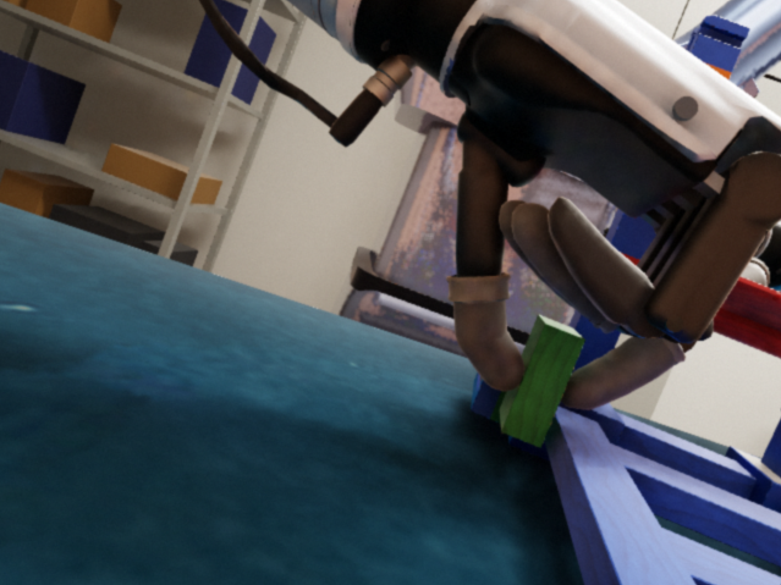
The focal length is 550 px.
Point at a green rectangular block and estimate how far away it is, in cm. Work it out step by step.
Pixel: (531, 414)
Edge pixels: (516, 438), (563, 323)
Apparent size = √((563 - 516)² + (438 - 323)²) = 124 px
Actual size ≈ 4.6 cm
Distance from the camera = focal length · actual size / apparent size = 550 · 4.6 / 124 = 20.4 cm
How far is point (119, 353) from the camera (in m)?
0.186
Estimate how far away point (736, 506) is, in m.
0.199
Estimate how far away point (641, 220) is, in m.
0.252
